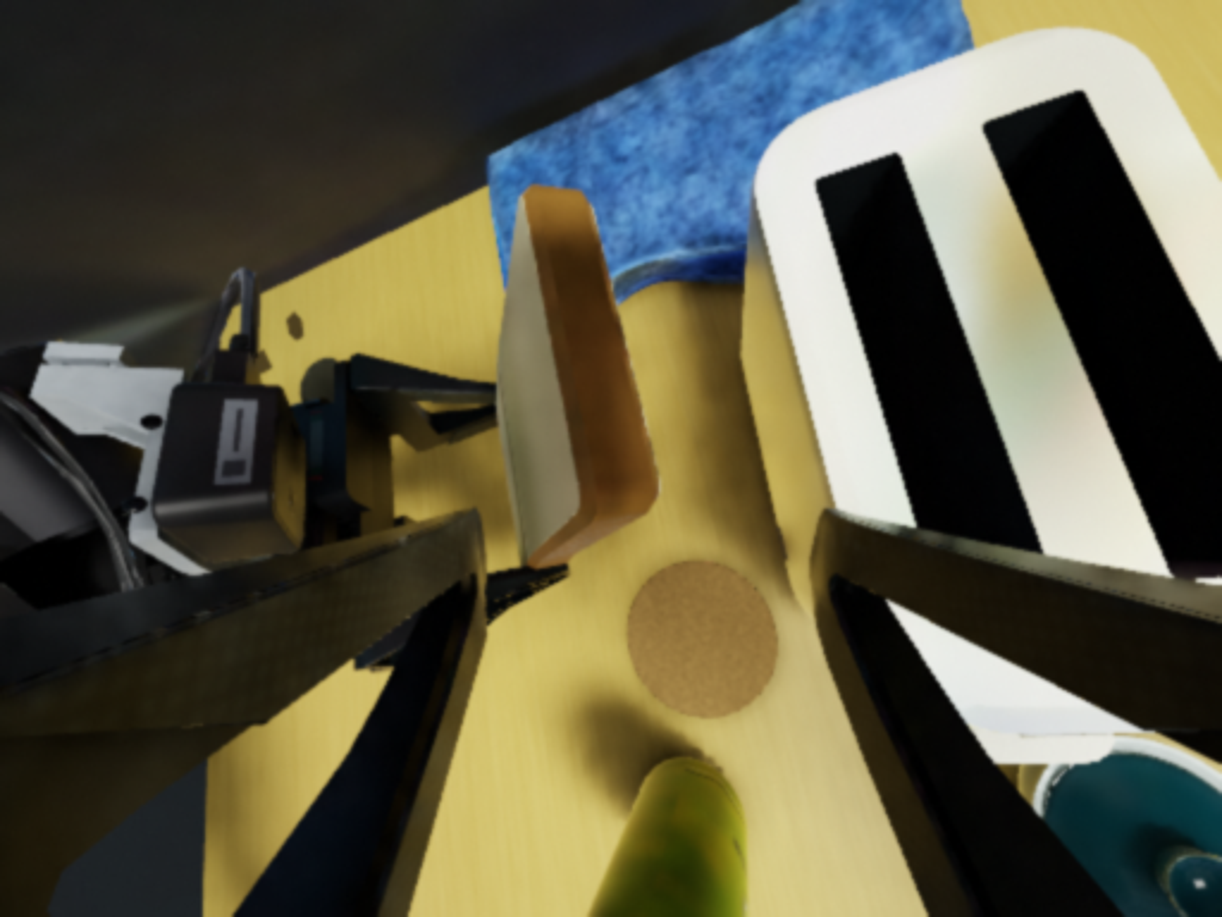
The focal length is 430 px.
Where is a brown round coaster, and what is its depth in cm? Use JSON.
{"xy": [705, 641], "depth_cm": 29.0}
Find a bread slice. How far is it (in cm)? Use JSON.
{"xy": [557, 416], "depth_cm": 10.6}
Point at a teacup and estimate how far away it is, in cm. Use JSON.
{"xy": [1175, 758], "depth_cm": 18.8}
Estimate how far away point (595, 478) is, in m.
0.094
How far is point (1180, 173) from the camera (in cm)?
12.4
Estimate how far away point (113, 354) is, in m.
0.120
